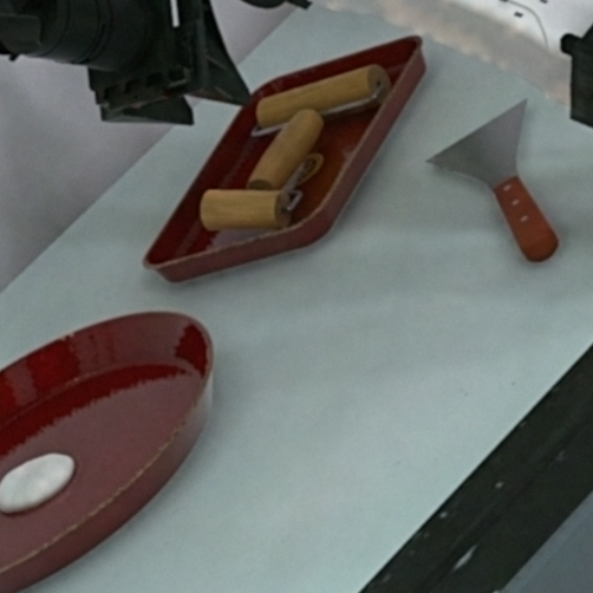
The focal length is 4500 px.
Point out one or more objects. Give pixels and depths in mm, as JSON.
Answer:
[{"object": "wooden double ended dough roller", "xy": [334, 96], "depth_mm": 3314}, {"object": "white dough", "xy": [17, 496], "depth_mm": 3080}, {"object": "metal scraper", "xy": [520, 212], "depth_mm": 3008}]

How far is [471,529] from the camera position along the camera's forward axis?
2.71 metres

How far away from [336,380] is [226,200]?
0.28 m

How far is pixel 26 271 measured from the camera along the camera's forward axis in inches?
135.14

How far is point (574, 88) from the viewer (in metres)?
2.79

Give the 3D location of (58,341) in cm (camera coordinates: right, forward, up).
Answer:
(-17.0, 320.8, -3.2)

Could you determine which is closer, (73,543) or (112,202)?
(73,543)

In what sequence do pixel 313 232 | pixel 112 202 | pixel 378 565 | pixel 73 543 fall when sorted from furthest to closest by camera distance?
pixel 112 202
pixel 313 232
pixel 73 543
pixel 378 565

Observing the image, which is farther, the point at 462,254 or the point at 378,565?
the point at 462,254

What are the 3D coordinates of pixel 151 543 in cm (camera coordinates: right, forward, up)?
(-9.4, 293.9, -16.1)

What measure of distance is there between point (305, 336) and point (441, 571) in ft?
1.37

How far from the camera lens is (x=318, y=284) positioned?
3127mm

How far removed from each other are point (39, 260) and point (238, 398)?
0.43 metres

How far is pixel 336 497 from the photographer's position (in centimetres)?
285.1

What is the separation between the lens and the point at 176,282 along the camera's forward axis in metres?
3.25

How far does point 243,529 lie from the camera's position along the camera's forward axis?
288.4 cm

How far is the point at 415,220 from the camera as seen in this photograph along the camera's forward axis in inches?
123.10

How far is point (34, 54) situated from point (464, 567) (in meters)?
0.59
